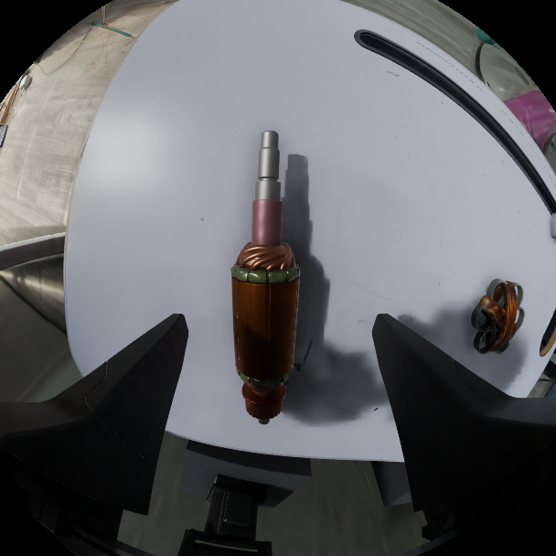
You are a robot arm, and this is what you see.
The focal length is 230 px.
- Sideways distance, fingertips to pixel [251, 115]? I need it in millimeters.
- 15 mm to the left.
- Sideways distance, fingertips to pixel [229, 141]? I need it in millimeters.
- 26 mm to the left.
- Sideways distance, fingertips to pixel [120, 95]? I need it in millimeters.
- 106 mm to the left.
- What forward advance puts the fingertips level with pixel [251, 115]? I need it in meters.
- 0.066 m.
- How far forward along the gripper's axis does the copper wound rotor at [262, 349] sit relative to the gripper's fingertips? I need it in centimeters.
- 0.7 cm.
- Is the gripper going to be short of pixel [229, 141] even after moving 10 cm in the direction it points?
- No.
